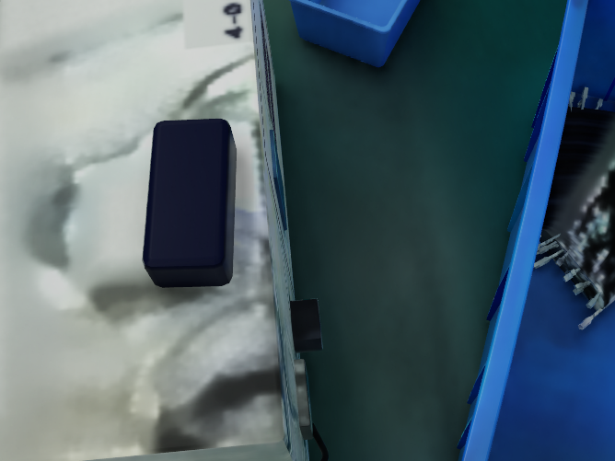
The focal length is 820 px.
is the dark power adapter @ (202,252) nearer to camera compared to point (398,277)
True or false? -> True
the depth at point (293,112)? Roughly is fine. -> 86 centimeters
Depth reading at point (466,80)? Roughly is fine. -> 87 centimeters
